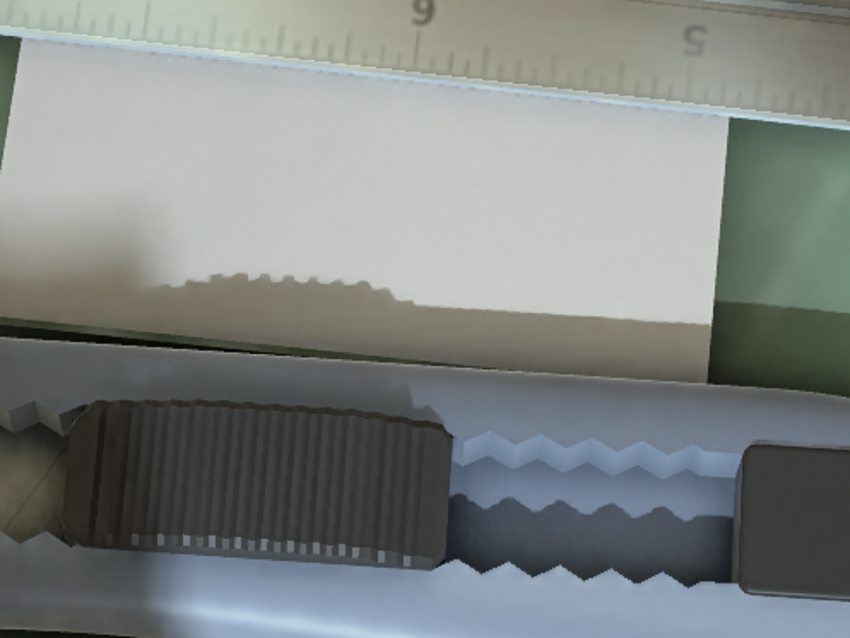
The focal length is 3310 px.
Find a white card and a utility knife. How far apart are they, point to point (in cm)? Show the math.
White card: pixel (392, 247), depth ≈ 30.1 cm
Utility knife: pixel (334, 515), depth ≈ 28.1 cm
Gap across the image ≈ 2.5 cm
Depth gap = 30.1 - 28.1 = 2.0 cm
Distance = √(gap across the image² + depth gap²) = √(2.5² + 2.0²) = 3.2 cm
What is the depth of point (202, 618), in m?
0.28
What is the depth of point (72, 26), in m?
0.31
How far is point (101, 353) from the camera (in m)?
0.29
